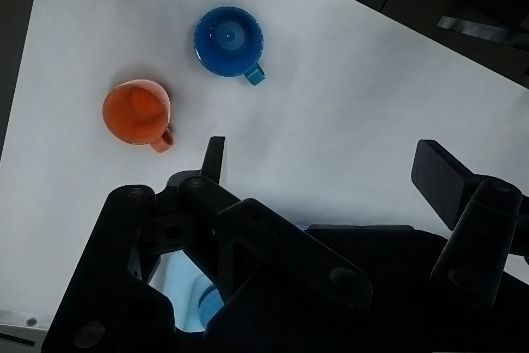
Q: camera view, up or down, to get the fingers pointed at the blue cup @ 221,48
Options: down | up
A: up
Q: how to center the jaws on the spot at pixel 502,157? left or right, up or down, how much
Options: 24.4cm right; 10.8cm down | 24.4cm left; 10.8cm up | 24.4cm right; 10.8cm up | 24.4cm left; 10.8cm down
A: 24.4cm right; 10.8cm down
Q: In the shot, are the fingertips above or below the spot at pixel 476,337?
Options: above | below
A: above
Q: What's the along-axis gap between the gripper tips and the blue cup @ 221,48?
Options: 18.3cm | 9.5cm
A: 18.3cm
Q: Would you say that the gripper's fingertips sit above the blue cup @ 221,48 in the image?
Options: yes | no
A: no
